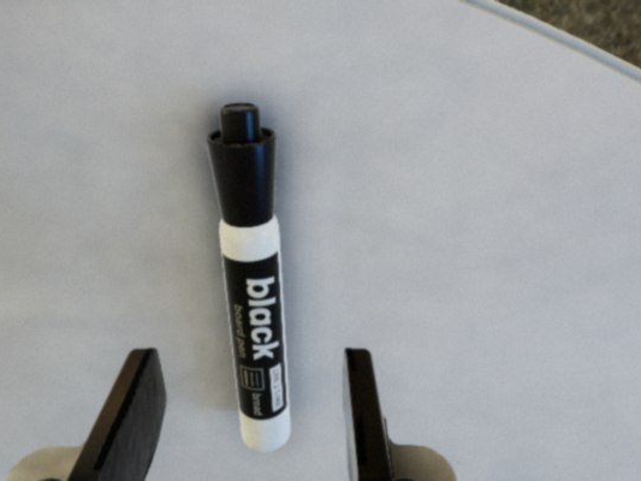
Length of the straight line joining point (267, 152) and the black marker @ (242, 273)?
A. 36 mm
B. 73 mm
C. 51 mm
A. 36 mm
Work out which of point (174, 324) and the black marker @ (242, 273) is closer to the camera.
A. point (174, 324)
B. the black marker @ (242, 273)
B. the black marker @ (242, 273)
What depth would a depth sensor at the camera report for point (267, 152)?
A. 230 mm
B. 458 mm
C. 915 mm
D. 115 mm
D. 115 mm
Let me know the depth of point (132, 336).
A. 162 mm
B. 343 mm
A. 162 mm
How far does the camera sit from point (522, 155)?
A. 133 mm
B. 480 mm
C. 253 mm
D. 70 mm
A. 133 mm
